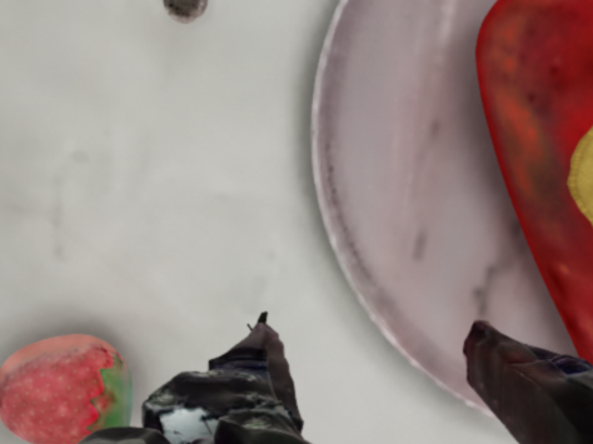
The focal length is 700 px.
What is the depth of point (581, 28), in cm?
23.5
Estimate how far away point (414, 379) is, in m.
0.322
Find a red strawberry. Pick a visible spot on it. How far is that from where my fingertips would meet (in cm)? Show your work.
Where the fingertips would meet: at (369, 341), depth ≈ 19.0 cm
Red strawberry: at (56, 377), depth ≈ 28.4 cm
Ahead = object depth − fingertip depth = 28.4 − 19.0 = 9.4 cm
Right of the fingertips ≈ -11.0 cm
Down from the fingertips ≈ 3.9 cm
Straight-line distance = √(ahead² + right² + down²) = √(9.4² + (-11.0)² + 3.9²) = 15.0 cm
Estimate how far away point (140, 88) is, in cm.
31.8
